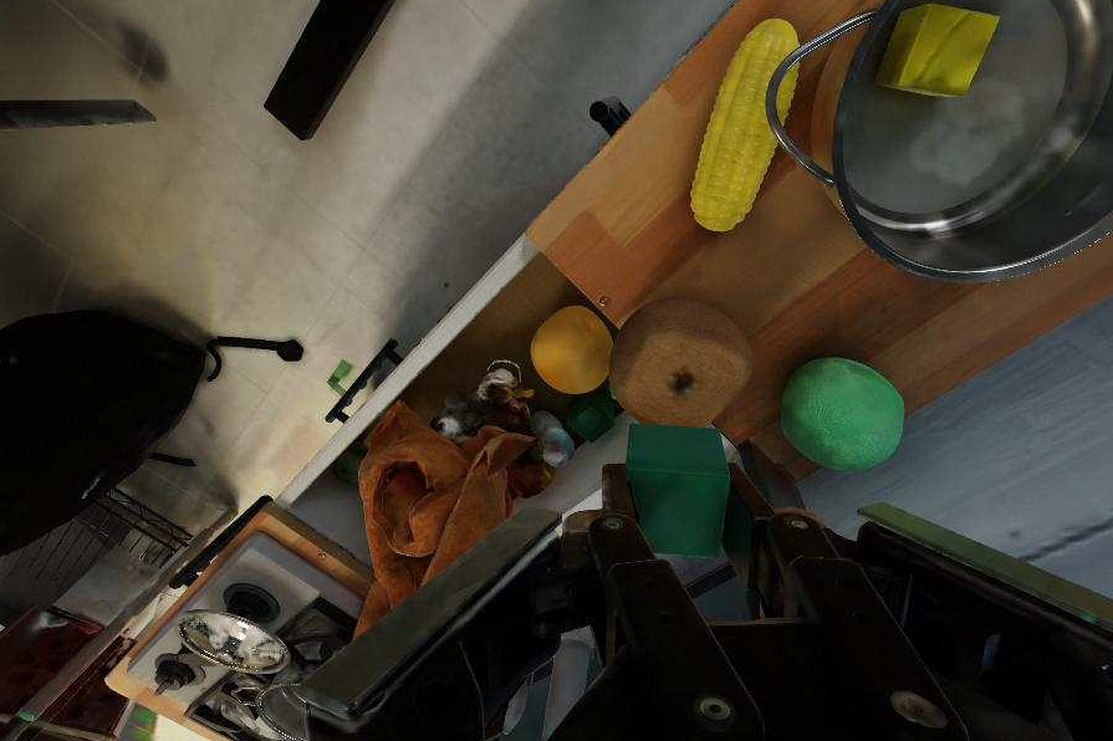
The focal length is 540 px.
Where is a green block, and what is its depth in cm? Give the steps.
Position in the image: (660, 483)
Opposite edges: (672, 554), (680, 426)
Size in pixels = √((680 - 672)² + (554 - 426)²) = 128 px
Physical size ≈ 3.9 cm
Distance = focal length × physical size / size in pixels = 540 × 3.9 / 128 = 16.5 cm
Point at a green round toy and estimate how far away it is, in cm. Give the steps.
Position in the image: (821, 418)
Opposite edges: (825, 466), (859, 363)
Size in pixels = √((859 - 825)² + (466 - 363)²) = 108 px
Physical size ≈ 6.0 cm
Distance = focal length × physical size / size in pixels = 540 × 6.0 / 108 = 30.0 cm
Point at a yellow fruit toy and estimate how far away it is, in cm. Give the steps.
Position in the image: (582, 349)
Opposite edges: (544, 380), (603, 322)
Size in pixels = √((603 - 544)² + (380 - 322)²) = 83 px
Physical size ≈ 6.1 cm
Distance = focal length × physical size / size in pixels = 540 × 6.1 / 83 = 39.7 cm
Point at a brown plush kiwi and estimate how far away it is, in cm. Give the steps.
Position in the image: (704, 349)
Opposite edges: (628, 412), (724, 315)
Size in pixels = √((724 - 628)² + (412 - 315)²) = 136 px
Physical size ≈ 7.3 cm
Distance = focal length × physical size / size in pixels = 540 × 7.3 / 136 = 29.0 cm
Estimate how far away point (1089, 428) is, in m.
0.256
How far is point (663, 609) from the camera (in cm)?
8.7
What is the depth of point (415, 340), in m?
1.002
